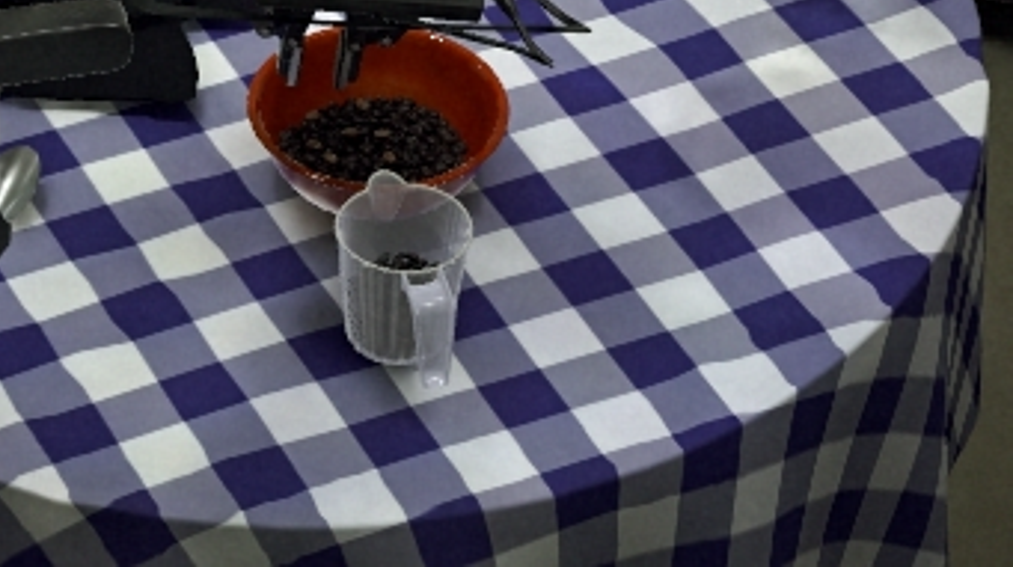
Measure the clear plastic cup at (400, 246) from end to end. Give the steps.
Real size ≈ 10.9 cm
Opposite edges: (382, 361), (411, 184)
Apparent size = √((411 - 382)² + (361 - 184)²) = 179 px
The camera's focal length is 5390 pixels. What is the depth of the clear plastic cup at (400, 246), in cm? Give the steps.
Depth = focal length · real size / apparent size = 5390 · 10.9 / 179 = 328.2 cm
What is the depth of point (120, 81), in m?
3.469
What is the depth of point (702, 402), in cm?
325.7
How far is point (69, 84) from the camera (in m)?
3.472
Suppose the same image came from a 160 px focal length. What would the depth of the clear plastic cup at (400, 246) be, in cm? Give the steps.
Depth = focal length · real size / apparent size = 160 · 10.9 / 179 = 9.7 cm
